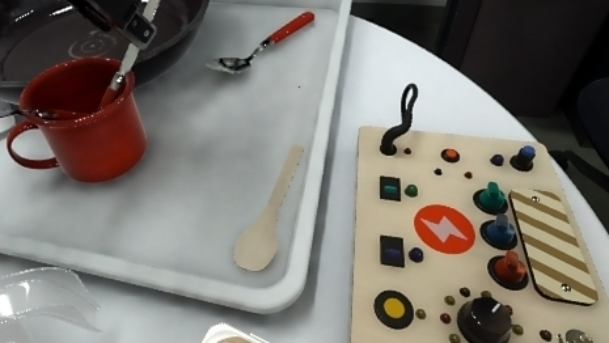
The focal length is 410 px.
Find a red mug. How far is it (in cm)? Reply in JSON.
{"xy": [109, 155], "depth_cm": 34.4}
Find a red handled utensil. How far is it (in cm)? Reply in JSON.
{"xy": [307, 16], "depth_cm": 54.2}
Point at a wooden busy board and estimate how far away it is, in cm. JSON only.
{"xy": [461, 248], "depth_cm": 27.4}
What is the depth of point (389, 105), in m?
0.43
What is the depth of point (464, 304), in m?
0.24
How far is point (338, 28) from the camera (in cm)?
48.7
